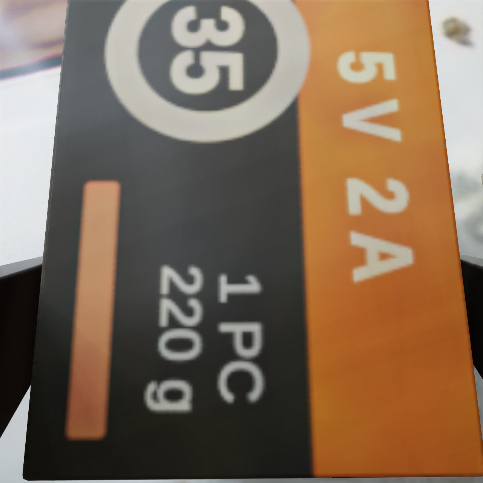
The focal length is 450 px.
Input: In the gripper frame, how far must I translate up or down so I'm aligned with the point at (173,14) (cm)? Roughly is fine.
Output: up 6
Input: How far are the tips of the gripper jaws from the point at (267,23) (cm)? Roughly is fine. Leave out the unit.
Output: 6
Input: How big is the sideways gap from the hand to the point at (209,14), and which way (cm)? Roughly is fine.
Output: left 1
Input: What lateral offset do the fingertips have to make up to be aligned with the point at (173,14) (cm)? Roughly is fine.
Output: left 2
Input: To get the point at (209,14) straight ahead of the gripper, up or down in its camera view?
Output: up
Input: For this image, determine the depth of the point at (209,14). Answer in cm. Roughly is fine. Leave out the unit.
Output: 9
